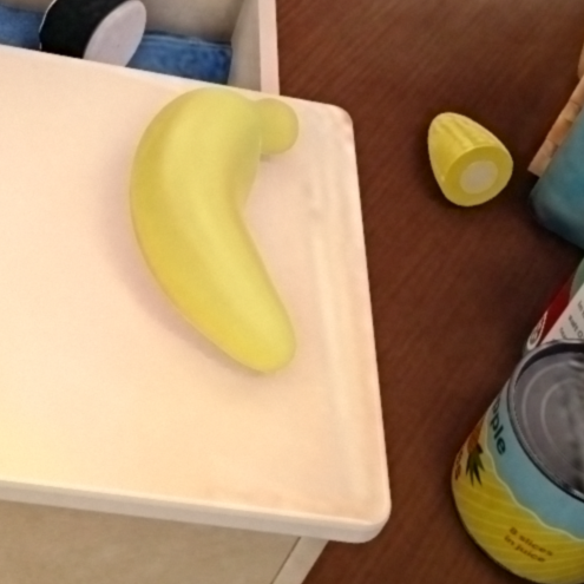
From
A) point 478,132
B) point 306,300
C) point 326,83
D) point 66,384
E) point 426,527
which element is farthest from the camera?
point 326,83

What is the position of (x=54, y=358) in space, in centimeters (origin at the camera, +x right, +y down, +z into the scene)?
(-6.1, 1.7, 37.1)

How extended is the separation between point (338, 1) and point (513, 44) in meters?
0.085

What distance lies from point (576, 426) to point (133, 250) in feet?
0.543

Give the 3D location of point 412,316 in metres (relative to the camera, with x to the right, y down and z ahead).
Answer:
(0.046, 0.009, 0.552)

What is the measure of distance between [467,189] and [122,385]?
25.2 cm

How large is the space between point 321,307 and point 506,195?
0.728 feet

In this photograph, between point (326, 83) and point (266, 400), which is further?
point (326, 83)

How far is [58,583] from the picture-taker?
411mm

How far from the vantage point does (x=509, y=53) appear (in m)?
0.668

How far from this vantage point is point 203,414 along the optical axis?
374mm

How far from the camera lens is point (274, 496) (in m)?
0.365

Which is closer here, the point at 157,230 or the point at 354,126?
the point at 157,230

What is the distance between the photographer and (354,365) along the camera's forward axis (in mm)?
398

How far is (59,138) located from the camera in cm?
41.7

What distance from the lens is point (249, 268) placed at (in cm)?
37.5

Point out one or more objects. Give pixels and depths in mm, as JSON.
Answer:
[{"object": "tin can", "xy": [583, 412], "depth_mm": 481}, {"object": "banana", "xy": [192, 233], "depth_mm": 372}]

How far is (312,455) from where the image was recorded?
375 millimetres
